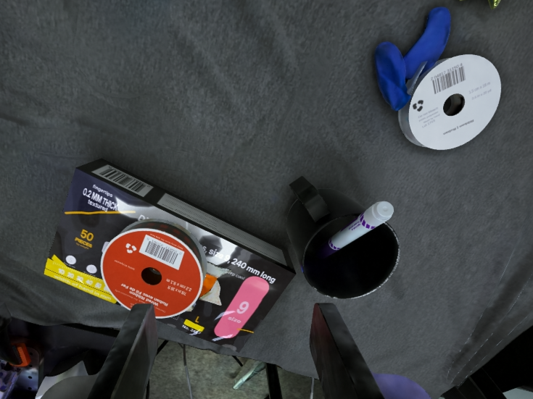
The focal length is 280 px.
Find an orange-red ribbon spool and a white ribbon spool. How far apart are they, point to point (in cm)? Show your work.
Orange-red ribbon spool: at (179, 263), depth ≈ 26.6 cm
White ribbon spool: at (463, 81), depth ≈ 26.3 cm
Offset across the image ≈ 31.3 cm
Depth offset = 26.6 - 26.3 = 0.3 cm
Total distance = √(offset across the image² + depth offset²) = √(31.3² + 0.3²) = 31.3 cm
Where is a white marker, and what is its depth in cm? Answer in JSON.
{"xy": [382, 210], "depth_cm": 19.1}
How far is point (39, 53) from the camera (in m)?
0.275
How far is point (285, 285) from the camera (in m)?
0.313
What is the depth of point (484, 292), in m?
0.376
